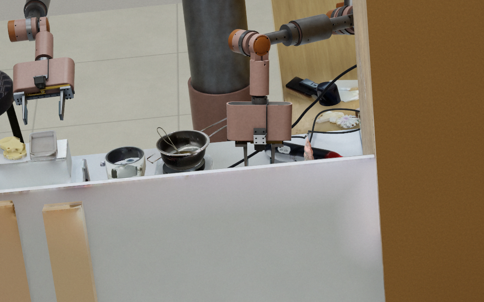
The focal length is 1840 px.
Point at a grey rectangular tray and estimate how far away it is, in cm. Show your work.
Position in the image: (47, 150)
Edge pixels: (29, 146), (57, 143)
Size in pixels = √((57 - 29)² + (146 - 143)²) = 28 px
Actual size ≈ 6.4 cm
Depth = focal length · actual size / size in pixels = 1840 · 6.4 / 28 = 420.6 cm
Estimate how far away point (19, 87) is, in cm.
435.4
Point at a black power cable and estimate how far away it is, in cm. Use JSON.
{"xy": [303, 114], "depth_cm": 433.8}
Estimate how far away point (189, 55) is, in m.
4.645
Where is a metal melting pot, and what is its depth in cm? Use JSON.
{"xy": [193, 144], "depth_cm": 431.8}
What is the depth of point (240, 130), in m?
4.143
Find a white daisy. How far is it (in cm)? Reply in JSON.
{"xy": [350, 119], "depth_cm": 453.9}
